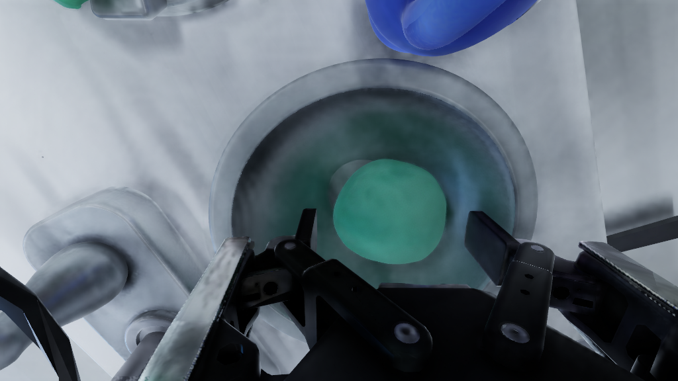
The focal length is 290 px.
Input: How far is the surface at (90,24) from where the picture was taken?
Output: Looks like 11.3 centimeters.
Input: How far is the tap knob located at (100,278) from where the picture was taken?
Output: Looks like 11.6 centimeters.
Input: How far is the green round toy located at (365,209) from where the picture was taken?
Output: Looks like 15.3 centimeters.
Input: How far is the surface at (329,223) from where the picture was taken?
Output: Looks like 21.0 centimeters.
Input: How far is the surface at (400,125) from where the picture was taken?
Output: Looks like 17.1 centimeters.
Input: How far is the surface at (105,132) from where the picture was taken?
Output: Looks like 12.8 centimeters.
